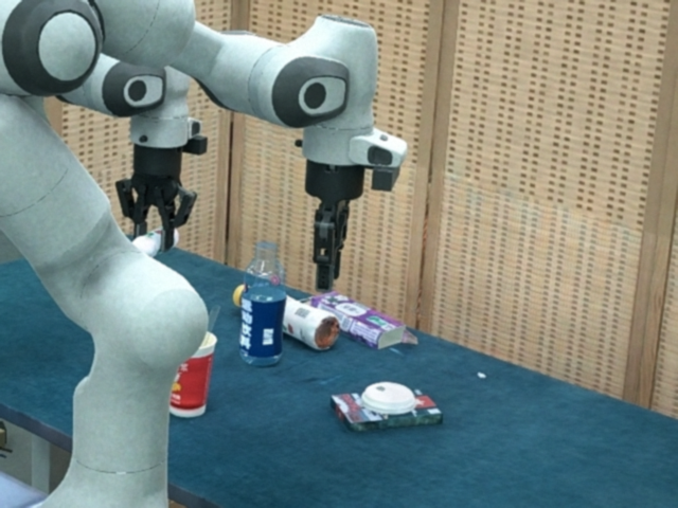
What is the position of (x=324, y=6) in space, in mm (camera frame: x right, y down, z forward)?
(-28, -492, 3142)

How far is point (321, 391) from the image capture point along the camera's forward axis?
245.5cm

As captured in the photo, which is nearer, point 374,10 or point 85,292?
point 85,292

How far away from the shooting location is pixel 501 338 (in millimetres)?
3038

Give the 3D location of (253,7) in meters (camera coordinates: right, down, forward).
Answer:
(-0.176, -0.507, 3.255)

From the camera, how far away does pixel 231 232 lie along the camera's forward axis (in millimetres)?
3412

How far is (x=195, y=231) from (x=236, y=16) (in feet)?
1.509

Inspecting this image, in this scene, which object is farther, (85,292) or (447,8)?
(447,8)

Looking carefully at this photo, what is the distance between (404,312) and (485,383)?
0.668m

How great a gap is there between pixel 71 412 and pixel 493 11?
1.118 meters

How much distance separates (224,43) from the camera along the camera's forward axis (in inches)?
76.01

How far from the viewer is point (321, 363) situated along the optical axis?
8.404 feet

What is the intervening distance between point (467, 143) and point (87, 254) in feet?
4.473

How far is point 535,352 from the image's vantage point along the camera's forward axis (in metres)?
2.993

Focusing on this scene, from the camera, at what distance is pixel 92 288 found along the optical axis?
1.742 m

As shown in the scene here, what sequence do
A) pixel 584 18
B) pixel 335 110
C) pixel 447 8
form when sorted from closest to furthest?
pixel 335 110
pixel 584 18
pixel 447 8

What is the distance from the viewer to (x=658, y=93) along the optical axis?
2.712 metres
